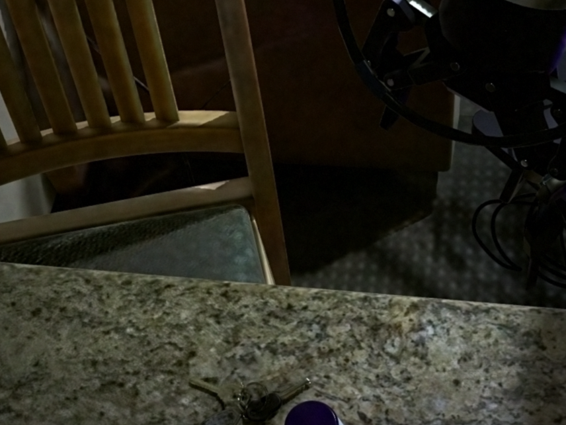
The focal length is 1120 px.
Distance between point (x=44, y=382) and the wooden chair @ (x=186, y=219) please About 53.5 cm.
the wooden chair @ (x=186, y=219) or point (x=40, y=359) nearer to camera Point (x=40, y=359).
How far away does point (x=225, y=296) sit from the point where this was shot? About 102.5 cm.
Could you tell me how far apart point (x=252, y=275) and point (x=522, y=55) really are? About 86.1 cm.
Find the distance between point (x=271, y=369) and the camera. About 97.8 cm.
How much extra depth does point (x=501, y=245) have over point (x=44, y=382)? About 118.3 cm.
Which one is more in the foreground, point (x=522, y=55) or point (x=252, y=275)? Point (x=522, y=55).
